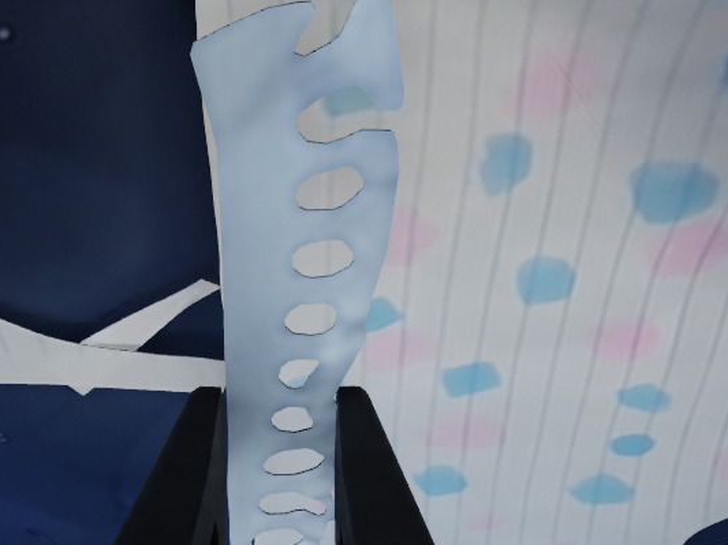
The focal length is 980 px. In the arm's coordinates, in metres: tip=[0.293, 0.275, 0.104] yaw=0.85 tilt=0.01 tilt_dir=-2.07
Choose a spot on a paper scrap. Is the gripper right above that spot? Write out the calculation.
Paper scrap: at (0, 351)
Going straight down, the gripper lands at: (287, 165)
Gap right in the image ≈ -0.059 m
Gap up in the image ≈ -0.054 m
Image right, in the arm's axes = (cos(yaw), sin(yaw)) = (cos(0.85), sin(0.85)) = (0.660, 0.751)
Image up, in the arm's axes = (-sin(yaw), cos(yaw)) = (-0.751, 0.660)
Move = gap right × image right + gap up × image up = -0.059 × (0.660, 0.751) + (-0.054) × (-0.751, 0.660) = (0.002, -0.080) m
Target = tip + move = (0.293, 0.275) + (0.002, -0.080) = (0.295, 0.195) m
Length of the move = √(0.002² + (-0.080)²) = 0.080 m
Lined up (within 0.02 m)? 0.080 ≥ 0.02, so no
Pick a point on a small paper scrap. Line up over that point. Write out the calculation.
Small paper scrap: at (131, 336)
Going straight down, the gripper lands at: (287, 165)
Gap right in the image ≈ -0.032 m
Gap up in the image ≈ -0.050 m
Image right, in the arm's axes = (cos(yaw), sin(yaw)) = (cos(0.85), sin(0.85)) = (0.660, 0.751)
Image up, in the arm's axes = (-sin(yaw), cos(yaw)) = (-0.751, 0.660)
Move = gap right × image right + gap up × image up = -0.032 × (0.660, 0.751) + (-0.050) × (-0.751, 0.660) = (0.016, -0.057) m
Target = tip + move = (0.293, 0.275) + (0.016, -0.057) = (0.309, 0.218) m
Length of the move = √(0.016² + (-0.057)²) = 0.059 m
Lined up before the move (within 0.02 m)? 0.059 ≥ 0.02, so no
